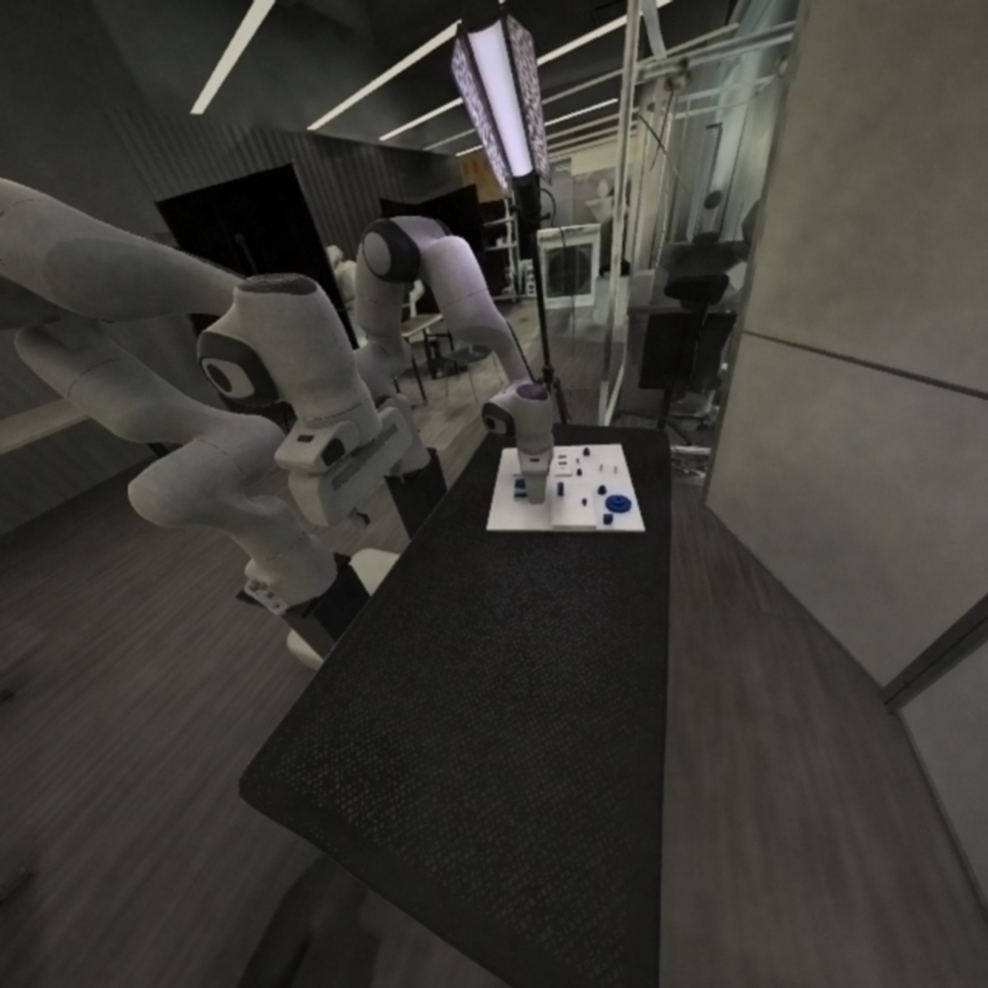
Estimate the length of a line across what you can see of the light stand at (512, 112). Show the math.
Physical size ≈ 10.8 cm
Endpoints: (470, 117), (541, 109)
Apparent size = sqrt((541 - 470)^2 + (117 - 109)^2) = 71 px
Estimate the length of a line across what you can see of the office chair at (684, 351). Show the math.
Physical size ≈ 43.6 cm
Endpoints: (645, 338), (719, 364)
Apparent size = sqrt((719 - 645)^2 + (364 - 338)^2) = 78 px
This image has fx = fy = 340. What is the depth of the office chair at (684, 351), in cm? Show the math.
Distance from the camera = focal length * physical size / apparent size = 340 * 43.6 / 78 = 190.1 cm
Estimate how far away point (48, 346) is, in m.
0.488
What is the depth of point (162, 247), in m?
0.419
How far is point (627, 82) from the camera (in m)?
1.324
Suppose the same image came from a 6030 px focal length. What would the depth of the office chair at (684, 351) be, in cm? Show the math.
Distance from the camera = focal length * physical size / apparent size = 6030 * 43.6 / 78 = 3370.6 cm
